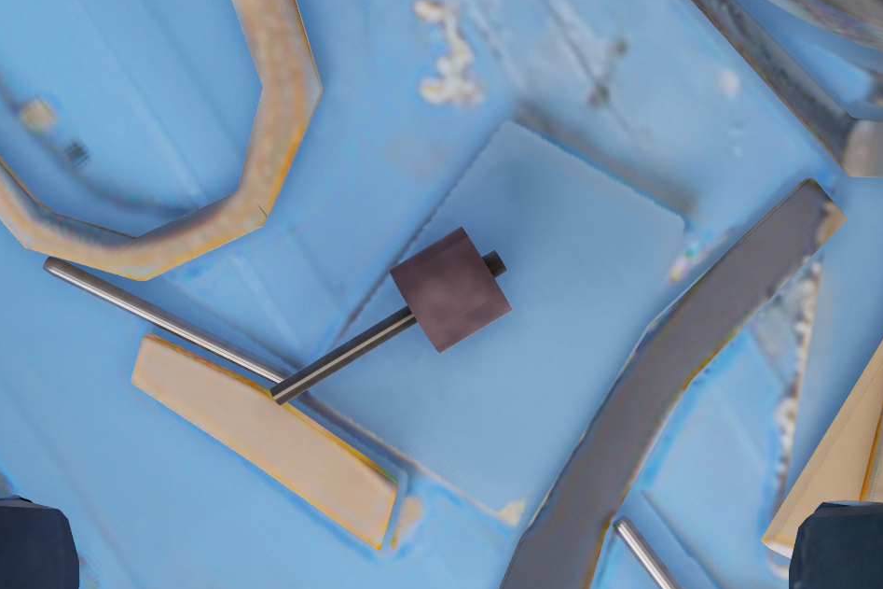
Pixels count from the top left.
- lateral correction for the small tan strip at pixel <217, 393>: Left.
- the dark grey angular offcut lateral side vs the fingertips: Right.
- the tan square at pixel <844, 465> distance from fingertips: 3 inches.
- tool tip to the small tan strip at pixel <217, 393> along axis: 2 inches.
